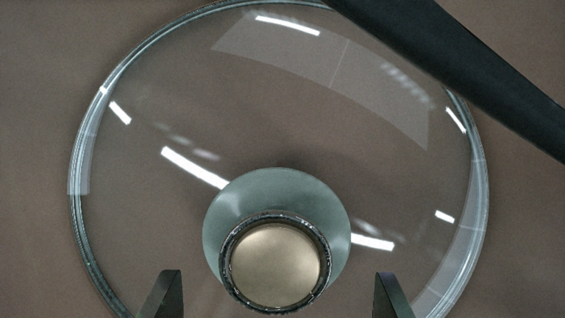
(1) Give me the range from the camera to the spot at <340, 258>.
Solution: ~18.9 centimeters
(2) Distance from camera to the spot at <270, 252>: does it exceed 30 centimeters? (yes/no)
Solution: no
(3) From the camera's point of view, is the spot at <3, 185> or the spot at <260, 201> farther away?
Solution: the spot at <3, 185>
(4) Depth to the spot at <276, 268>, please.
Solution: ~16.1 centimeters
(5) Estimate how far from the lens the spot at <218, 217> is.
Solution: ~18.4 centimeters
